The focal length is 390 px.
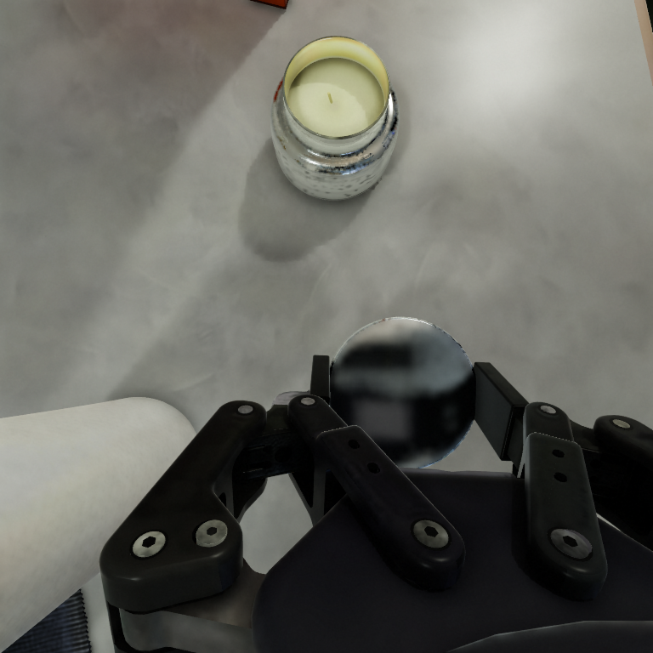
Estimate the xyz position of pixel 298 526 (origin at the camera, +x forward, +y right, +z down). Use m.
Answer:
(0.252, -0.019, 0.130)

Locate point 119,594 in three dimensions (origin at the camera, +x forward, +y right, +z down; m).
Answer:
(0.064, -0.034, 0.044)

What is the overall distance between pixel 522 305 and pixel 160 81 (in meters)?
0.30

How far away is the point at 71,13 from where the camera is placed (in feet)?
0.90

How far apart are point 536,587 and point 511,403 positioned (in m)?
0.07

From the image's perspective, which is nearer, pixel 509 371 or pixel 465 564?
pixel 465 564

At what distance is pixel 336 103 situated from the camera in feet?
0.74

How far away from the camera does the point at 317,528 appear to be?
77mm

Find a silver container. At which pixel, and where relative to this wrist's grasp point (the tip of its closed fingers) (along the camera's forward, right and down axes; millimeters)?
(330, 122), offset (56, -29, -140)

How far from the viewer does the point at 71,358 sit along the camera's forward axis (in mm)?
258

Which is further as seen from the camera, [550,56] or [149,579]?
[550,56]

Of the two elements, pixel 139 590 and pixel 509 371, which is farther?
pixel 509 371

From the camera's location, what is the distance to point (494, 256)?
266 mm

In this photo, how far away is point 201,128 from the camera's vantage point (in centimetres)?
27.0

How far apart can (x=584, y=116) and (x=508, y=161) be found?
65 mm

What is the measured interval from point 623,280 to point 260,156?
0.26 metres

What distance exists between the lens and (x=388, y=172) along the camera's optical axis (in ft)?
0.88

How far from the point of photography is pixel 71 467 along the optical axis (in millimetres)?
144
